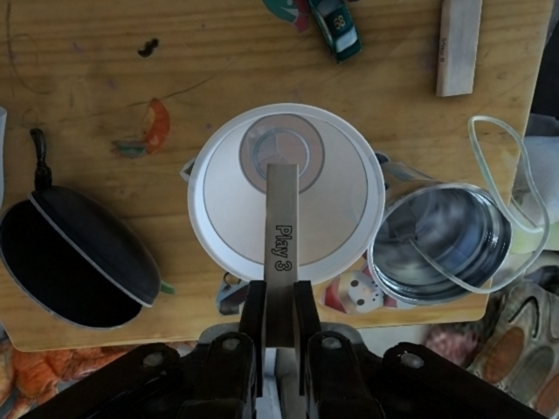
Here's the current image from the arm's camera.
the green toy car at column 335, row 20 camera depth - 24.8 cm
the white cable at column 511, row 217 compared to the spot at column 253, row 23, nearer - the white cable at column 511, row 217
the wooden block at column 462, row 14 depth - 25.2 cm
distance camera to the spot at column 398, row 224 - 28.8 cm
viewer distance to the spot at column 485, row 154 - 31.2 cm
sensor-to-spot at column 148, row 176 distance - 31.6 cm
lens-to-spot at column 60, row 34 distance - 26.7 cm
